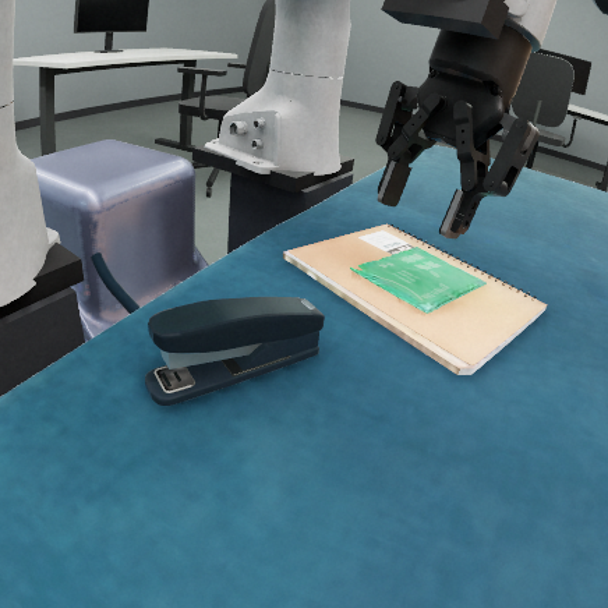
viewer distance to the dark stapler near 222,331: 267 mm
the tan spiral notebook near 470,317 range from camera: 378 mm
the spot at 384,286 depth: 403 mm
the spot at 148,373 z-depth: 286 mm
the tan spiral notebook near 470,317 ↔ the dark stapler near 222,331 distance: 218 mm
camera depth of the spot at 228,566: 192 mm
